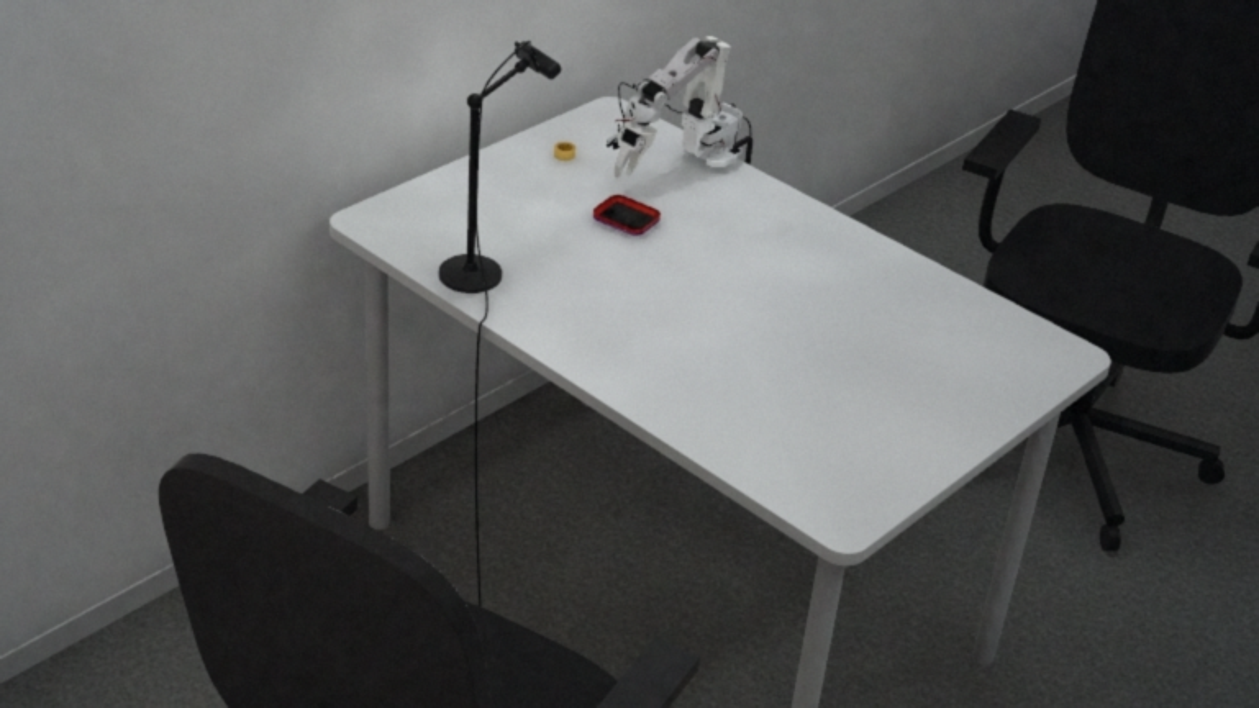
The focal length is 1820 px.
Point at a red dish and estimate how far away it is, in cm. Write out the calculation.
Pixel: (618, 208)
Endpoints: (601, 203), (652, 223)
Apparent size = √((652 - 601)² + (223 - 203)²) = 55 px
True size ≈ 10.6 cm
Depth = focal length · true size / apparent size = 1820 · 10.6 / 55 = 350.8 cm
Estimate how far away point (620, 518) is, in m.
3.745
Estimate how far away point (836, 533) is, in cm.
266.9
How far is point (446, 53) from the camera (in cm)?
336.6
